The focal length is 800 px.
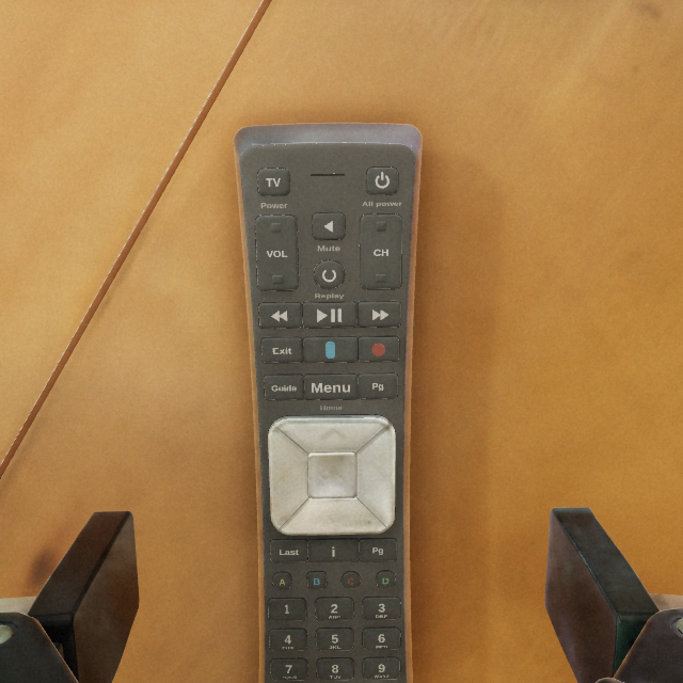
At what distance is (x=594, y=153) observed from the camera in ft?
0.72

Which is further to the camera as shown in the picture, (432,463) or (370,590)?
(432,463)

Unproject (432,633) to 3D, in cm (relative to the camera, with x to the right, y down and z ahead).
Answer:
(2.9, 9.4, 25.9)

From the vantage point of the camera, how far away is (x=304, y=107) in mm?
217

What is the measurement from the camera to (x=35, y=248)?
0.744 ft

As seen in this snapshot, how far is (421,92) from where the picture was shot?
0.711ft

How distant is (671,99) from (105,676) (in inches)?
7.69

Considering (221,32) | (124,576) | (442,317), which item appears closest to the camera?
(124,576)

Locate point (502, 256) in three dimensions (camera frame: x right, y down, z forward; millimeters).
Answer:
(46, -24, 228)

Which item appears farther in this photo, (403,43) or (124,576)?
(403,43)

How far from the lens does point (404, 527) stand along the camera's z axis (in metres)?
0.22

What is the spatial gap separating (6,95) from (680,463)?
221mm

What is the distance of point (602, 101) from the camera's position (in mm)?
218

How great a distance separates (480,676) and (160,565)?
11.0 cm

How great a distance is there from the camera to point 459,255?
228 millimetres

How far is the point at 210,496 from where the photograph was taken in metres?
0.25

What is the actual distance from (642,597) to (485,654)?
15.6cm
